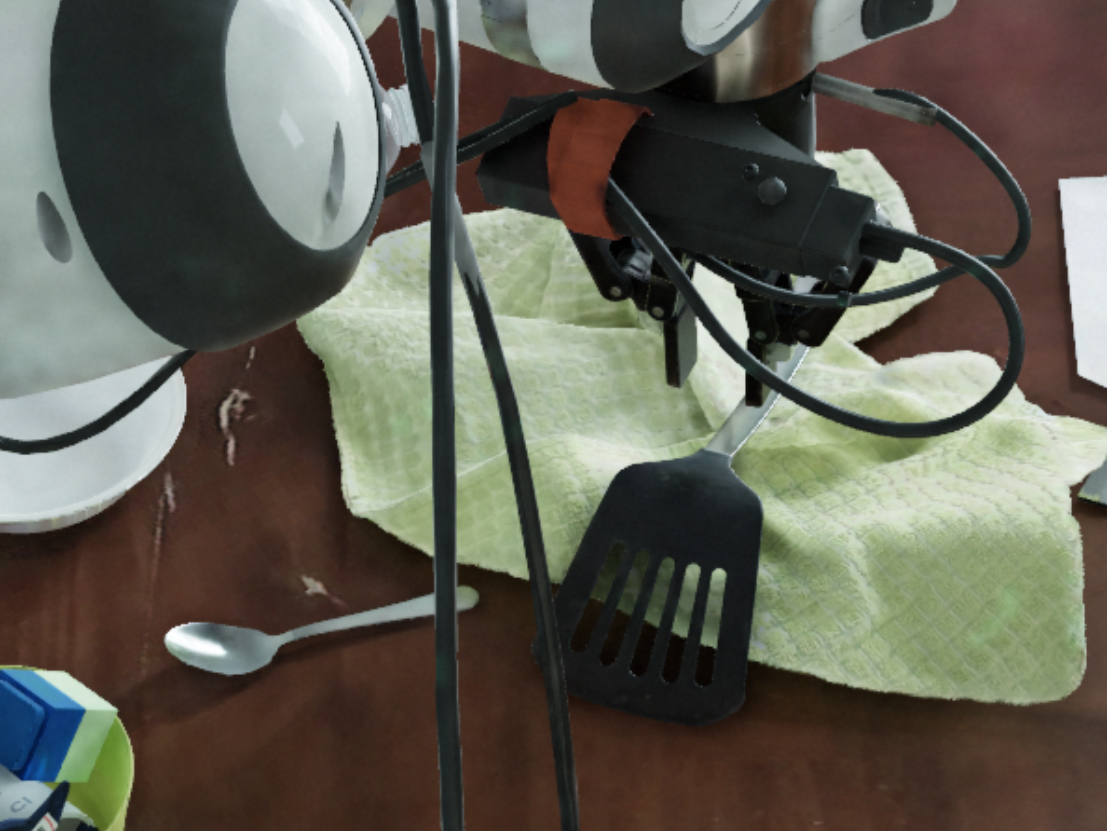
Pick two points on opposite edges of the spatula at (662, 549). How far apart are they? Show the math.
True span ≈ 7.3 cm
Edges: (581, 540), (758, 561)
Apparent span = √((758 − 581)² + (561 − 540)²) = 178 px
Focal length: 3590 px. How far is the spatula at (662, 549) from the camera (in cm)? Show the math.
Distance from the camera = focal length × true span ÷ apparent span = 3590 × 7.3 ÷ 178 = 147.2 cm
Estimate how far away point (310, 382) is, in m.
1.608
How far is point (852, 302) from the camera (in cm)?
133.1
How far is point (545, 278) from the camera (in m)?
1.615
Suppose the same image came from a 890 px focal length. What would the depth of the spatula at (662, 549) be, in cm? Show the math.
Distance from the camera = focal length × true span ÷ apparent span = 890 × 7.3 ÷ 178 = 36.5 cm
